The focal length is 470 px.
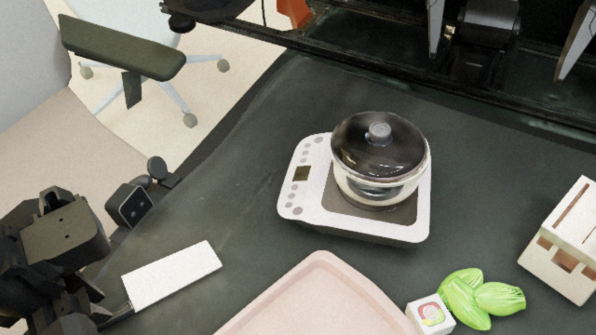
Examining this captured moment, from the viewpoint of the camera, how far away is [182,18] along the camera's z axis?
2.931ft

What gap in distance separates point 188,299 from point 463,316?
29.8cm

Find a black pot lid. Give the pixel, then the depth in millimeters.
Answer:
[393, 157], 530 millimeters

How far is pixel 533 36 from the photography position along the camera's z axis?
859 mm

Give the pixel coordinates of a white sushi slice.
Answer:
(421, 313)

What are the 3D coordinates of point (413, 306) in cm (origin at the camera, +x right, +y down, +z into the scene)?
(12.1, 14.6, 49.3)

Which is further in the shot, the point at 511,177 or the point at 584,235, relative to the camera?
the point at 511,177

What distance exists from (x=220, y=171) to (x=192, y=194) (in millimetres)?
51

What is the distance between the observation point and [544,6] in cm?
81.6

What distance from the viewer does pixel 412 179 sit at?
1.724 ft

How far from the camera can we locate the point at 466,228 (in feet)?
1.92

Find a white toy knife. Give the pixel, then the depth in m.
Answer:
(162, 277), 0.537 m

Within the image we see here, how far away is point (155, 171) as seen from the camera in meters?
0.62

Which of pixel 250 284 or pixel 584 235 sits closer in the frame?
pixel 584 235

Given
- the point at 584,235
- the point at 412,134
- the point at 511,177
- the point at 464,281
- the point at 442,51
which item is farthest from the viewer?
the point at 442,51

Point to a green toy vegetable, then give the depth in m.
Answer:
(458, 295), 0.502 m

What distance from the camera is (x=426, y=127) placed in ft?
2.32

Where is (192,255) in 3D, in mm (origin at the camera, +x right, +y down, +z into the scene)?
(-125, 104, 558)

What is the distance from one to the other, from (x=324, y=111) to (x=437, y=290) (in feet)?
1.08

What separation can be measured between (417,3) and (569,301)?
1.968 ft

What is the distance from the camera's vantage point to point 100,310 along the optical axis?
45.5 cm
